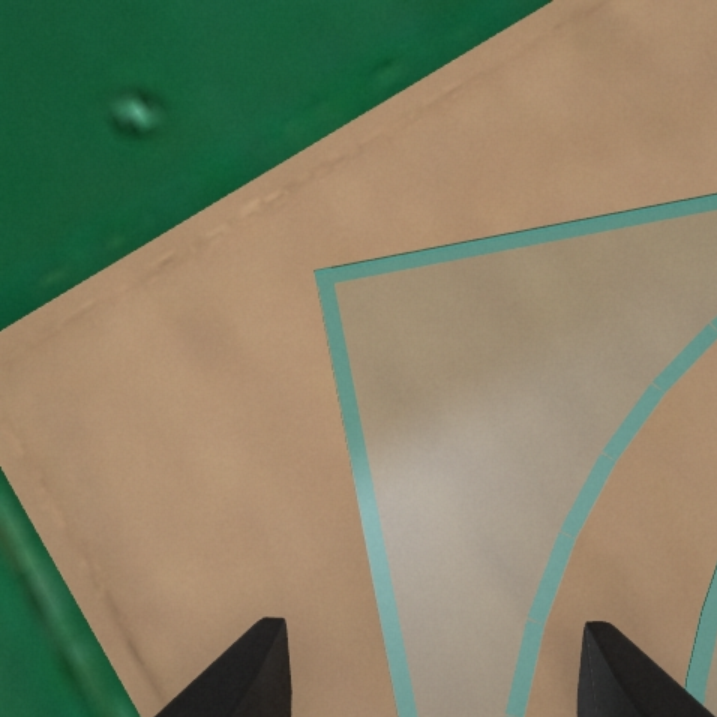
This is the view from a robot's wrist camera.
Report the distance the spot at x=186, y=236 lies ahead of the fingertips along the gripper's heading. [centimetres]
About 4.3 cm.
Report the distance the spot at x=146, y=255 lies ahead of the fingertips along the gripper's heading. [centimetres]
About 4.1 cm.
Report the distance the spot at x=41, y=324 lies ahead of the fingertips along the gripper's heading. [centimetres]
About 3.4 cm.
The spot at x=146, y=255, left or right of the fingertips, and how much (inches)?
Roughly 1.7 in left for the spot at x=146, y=255.
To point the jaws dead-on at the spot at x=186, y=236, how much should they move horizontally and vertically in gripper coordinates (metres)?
The gripper should go 0.037 m left and 0.040 m up.
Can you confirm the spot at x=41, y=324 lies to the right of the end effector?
No
